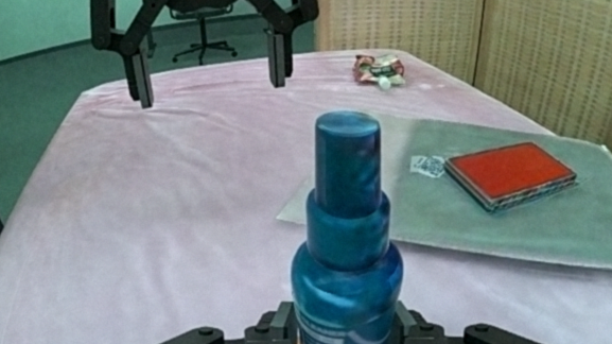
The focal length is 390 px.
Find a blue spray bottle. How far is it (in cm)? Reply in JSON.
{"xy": [347, 301], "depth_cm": 12.0}
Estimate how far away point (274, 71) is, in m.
0.257
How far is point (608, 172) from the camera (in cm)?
35.7
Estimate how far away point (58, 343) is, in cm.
20.4
